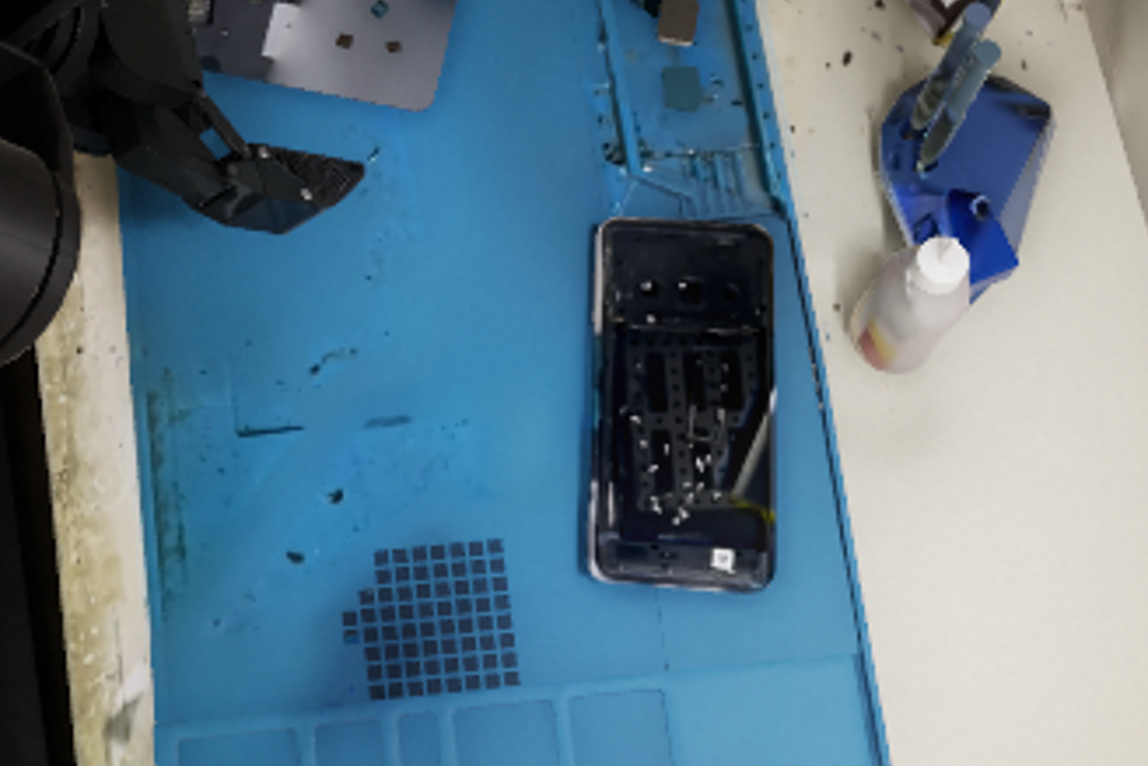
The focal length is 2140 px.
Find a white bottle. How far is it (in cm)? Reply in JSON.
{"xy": [908, 313], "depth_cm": 86.1}
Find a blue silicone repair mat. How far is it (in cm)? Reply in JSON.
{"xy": [358, 669], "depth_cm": 86.9}
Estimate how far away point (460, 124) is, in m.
0.953
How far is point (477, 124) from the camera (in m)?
0.953
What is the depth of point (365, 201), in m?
0.939
